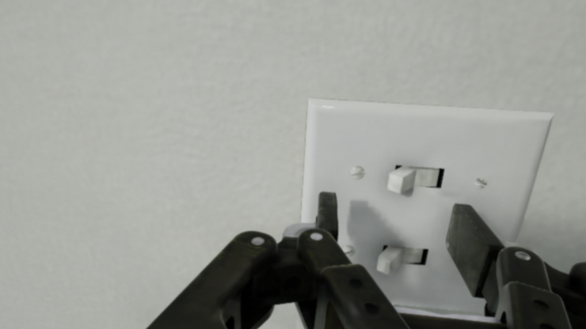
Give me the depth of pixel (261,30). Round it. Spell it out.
seventeen centimetres
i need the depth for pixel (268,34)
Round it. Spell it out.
seventeen centimetres
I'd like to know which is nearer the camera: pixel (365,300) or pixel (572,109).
pixel (365,300)
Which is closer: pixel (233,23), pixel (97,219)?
pixel (233,23)
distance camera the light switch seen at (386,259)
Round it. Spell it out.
eighteen centimetres
